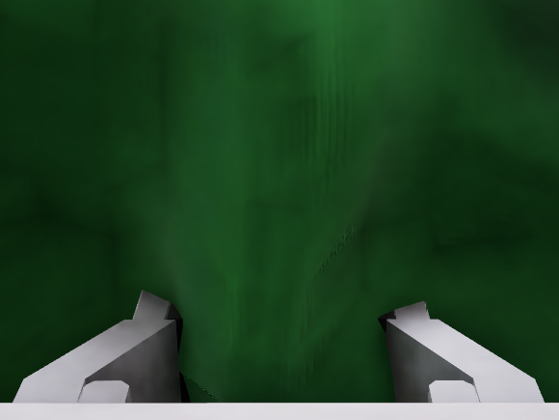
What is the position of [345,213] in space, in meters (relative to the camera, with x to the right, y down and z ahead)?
(0.009, 0.000, 0.114)

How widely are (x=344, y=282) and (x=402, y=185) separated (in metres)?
0.02

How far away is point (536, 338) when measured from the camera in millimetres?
139

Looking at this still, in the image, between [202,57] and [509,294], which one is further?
[509,294]

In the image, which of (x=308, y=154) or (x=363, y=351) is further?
(x=363, y=351)

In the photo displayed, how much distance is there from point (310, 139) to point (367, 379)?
0.132ft

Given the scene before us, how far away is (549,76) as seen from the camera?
0.456 feet

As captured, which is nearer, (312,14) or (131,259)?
(312,14)

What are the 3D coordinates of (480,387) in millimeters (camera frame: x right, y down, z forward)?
(25, 22, 109)

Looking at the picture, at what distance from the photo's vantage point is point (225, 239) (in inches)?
4.25

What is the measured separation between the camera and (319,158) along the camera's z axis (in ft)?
0.34

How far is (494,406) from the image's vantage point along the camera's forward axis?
0.09 m

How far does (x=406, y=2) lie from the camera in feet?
0.40

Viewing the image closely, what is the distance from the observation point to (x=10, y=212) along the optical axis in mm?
135

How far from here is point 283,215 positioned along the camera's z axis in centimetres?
10.6

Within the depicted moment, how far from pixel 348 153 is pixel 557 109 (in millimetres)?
45

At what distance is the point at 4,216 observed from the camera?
135mm

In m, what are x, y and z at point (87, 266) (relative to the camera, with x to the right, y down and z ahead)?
(-0.030, 0.009, 0.139)

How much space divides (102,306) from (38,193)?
2.1 centimetres

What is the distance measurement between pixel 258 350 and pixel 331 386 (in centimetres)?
1.5
